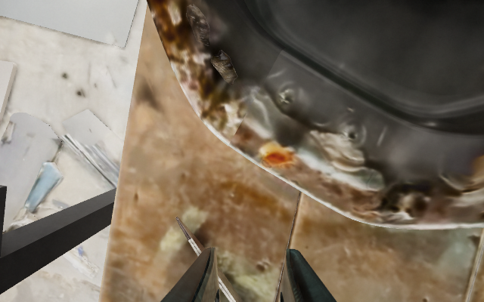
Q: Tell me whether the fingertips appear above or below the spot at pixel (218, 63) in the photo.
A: below
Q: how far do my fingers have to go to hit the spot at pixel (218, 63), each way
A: 1.7 cm left, 4.9 cm up, 8.6 cm forward
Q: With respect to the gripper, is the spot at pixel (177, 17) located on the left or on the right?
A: left
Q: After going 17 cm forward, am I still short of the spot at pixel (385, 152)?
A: nope
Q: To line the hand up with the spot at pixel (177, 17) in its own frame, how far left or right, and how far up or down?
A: 3.6 cm left, 7.0 cm up
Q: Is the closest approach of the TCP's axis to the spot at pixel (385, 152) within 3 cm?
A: nope
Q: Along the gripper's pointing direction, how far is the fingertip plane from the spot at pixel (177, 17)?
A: approximately 9.0 cm
